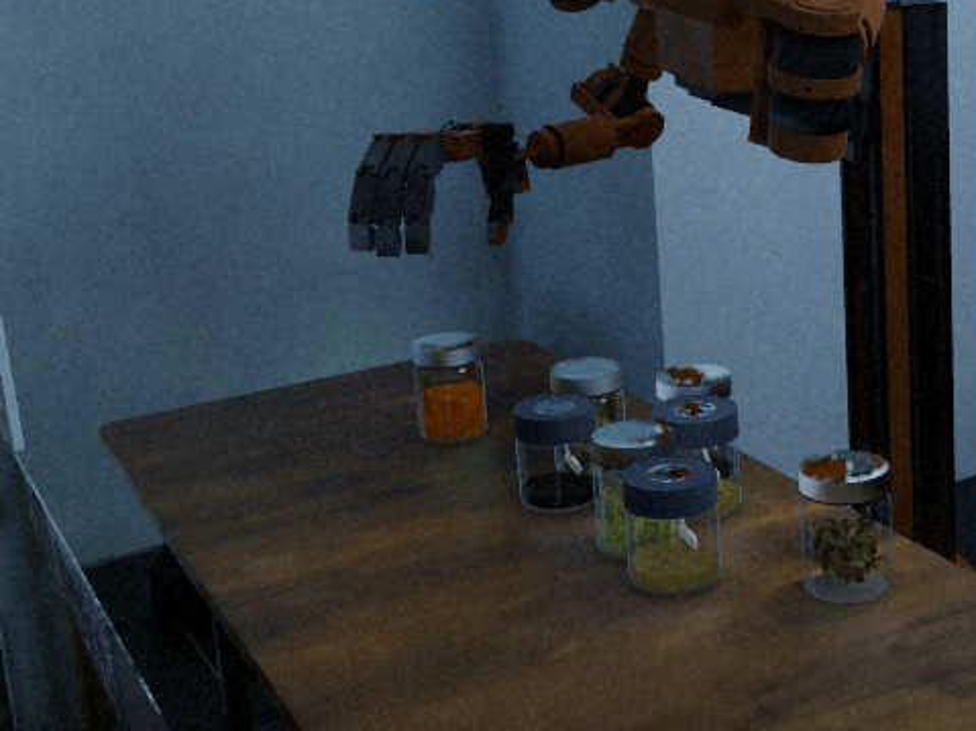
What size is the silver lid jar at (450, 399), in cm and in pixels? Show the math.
Actual span ≈ 9.0 cm
Edge pixels: (447, 368), (455, 441)
Span in the image = sqrt((455 - 447)^2 + (441 - 368)^2) = 73 px
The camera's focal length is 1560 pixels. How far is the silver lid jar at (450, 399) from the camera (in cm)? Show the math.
Distance = focal length * actual span / span in the image = 1560 * 9.0 / 73 = 192.3 cm
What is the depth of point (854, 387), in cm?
233.0
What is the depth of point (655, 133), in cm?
260.7
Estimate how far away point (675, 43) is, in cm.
214.3
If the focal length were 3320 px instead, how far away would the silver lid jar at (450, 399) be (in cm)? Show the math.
Distance = focal length * actual span / span in the image = 3320 * 9.0 / 73 = 409.3 cm
